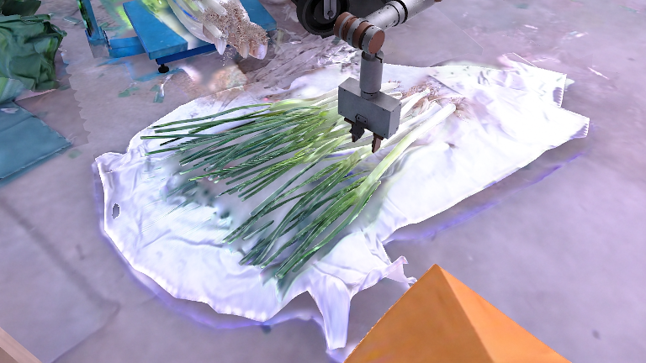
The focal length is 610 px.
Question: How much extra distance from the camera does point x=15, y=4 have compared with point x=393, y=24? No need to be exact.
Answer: 0.6 m

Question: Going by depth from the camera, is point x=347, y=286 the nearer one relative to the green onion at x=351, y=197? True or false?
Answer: true

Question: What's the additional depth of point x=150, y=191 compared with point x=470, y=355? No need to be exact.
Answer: 0.6 m

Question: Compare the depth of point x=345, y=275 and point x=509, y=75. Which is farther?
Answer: point x=509, y=75

